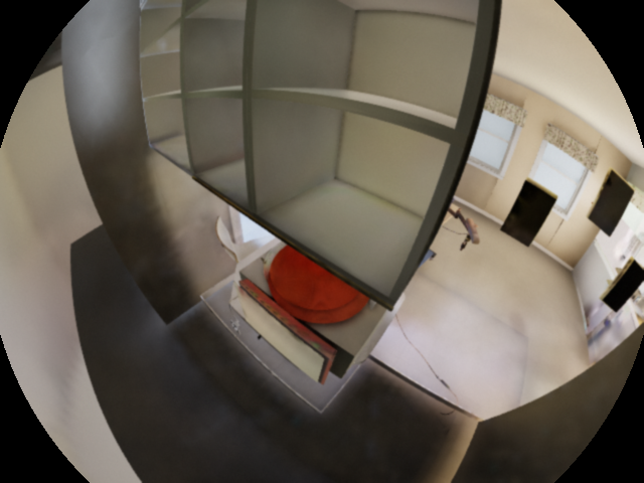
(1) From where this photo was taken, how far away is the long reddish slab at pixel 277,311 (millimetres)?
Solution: 730 mm
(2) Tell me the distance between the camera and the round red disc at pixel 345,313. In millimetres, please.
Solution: 767 mm
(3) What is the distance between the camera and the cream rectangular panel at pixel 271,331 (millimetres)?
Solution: 846 mm
